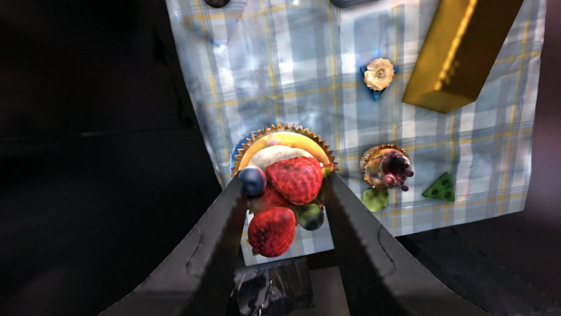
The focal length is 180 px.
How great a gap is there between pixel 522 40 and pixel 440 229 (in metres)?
0.59

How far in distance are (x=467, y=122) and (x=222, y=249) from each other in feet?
1.25

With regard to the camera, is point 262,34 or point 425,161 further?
point 425,161

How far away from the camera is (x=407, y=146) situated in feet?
0.91

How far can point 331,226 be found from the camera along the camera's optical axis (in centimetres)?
8.4

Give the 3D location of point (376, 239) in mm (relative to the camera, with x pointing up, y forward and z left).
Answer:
(-27, 58, -32)

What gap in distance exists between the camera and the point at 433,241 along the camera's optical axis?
0.57 meters

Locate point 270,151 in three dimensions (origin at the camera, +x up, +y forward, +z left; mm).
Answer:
(3, 88, 5)

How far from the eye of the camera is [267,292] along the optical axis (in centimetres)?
54.7

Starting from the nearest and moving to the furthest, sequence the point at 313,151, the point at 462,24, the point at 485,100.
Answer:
the point at 313,151, the point at 462,24, the point at 485,100

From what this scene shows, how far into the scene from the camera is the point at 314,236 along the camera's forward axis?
1.034 feet

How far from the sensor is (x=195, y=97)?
0.26 meters

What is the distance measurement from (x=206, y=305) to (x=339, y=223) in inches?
2.15

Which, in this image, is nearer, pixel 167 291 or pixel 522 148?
pixel 167 291

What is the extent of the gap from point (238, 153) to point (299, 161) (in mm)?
129

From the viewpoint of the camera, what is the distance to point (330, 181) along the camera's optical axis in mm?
82

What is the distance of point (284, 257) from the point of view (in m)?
0.33
